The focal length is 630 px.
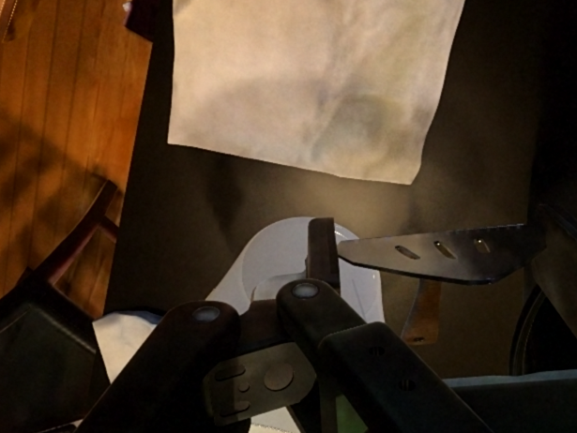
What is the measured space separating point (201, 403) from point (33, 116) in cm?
156.1

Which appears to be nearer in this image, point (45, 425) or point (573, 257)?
point (573, 257)

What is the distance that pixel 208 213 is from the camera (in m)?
0.699

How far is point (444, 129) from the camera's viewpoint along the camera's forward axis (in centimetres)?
60.9

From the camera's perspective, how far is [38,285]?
1.249 metres

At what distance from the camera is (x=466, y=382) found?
99 millimetres

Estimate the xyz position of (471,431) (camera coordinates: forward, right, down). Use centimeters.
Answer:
(7.8, 2.3, 2.7)

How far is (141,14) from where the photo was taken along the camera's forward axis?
129.6cm

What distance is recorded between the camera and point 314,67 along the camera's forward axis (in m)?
0.573

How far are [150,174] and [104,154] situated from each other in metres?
0.919

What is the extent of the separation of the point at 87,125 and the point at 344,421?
1.524 metres

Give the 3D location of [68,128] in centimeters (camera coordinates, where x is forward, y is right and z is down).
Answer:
(154.2, -51.7, -20.9)

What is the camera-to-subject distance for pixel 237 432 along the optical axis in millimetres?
122

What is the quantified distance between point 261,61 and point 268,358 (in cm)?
49.1

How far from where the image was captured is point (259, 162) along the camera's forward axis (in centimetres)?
66.1

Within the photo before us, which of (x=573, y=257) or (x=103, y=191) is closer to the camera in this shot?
(x=573, y=257)

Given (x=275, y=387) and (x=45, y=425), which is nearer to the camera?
(x=275, y=387)
